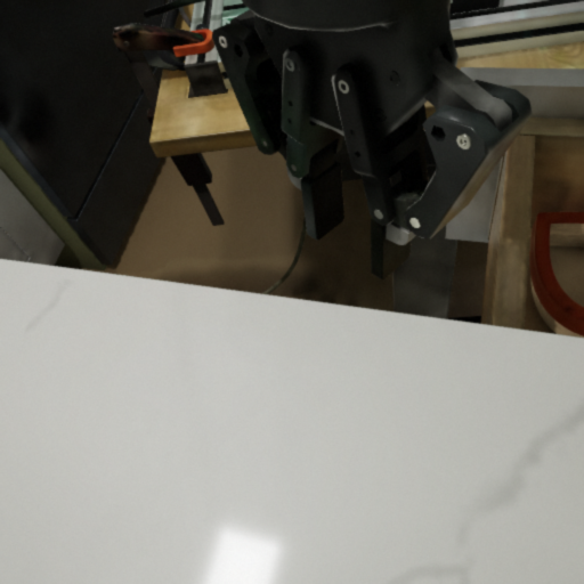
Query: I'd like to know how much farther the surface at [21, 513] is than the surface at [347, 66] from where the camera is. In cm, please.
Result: Roughly 3.6 cm farther from the camera.
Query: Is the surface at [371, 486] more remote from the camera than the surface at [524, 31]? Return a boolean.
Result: false
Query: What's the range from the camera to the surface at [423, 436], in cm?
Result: 22.2 cm.
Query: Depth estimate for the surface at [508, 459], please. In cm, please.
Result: 21.3 cm or so.
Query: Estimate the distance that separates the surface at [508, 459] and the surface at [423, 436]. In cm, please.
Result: Estimated: 3.1 cm.
